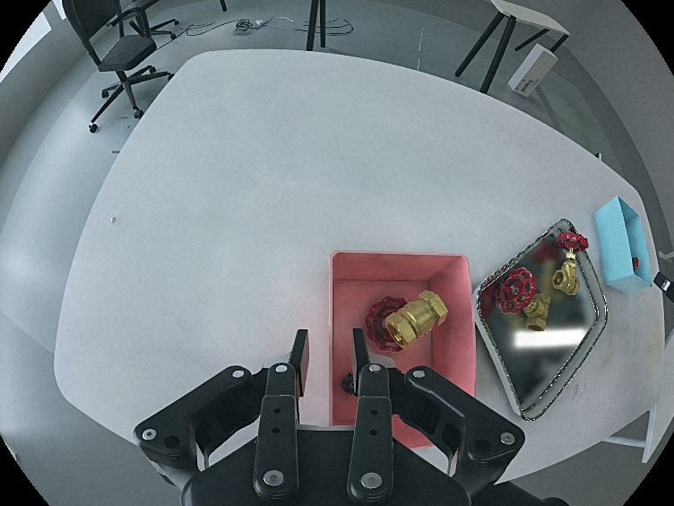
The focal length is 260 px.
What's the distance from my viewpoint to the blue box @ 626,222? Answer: The camera is 279 millimeters from the blue box @ 626,222.
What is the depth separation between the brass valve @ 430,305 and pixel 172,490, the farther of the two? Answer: Looks like 474 millimeters.
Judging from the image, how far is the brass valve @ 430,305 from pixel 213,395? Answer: It comes to 135 millimeters.
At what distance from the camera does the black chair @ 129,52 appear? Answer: Roughly 809 millimeters.
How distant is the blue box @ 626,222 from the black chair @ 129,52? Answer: Around 2053 millimeters, point to point.
